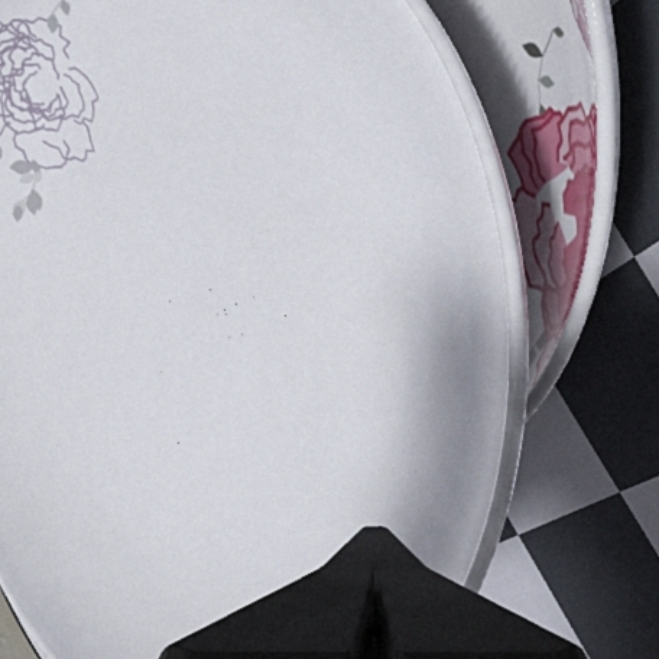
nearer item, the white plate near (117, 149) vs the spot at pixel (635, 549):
the spot at pixel (635, 549)
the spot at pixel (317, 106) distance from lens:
26 cm
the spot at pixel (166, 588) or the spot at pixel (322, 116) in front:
the spot at pixel (322, 116)
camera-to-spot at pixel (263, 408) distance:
28 cm
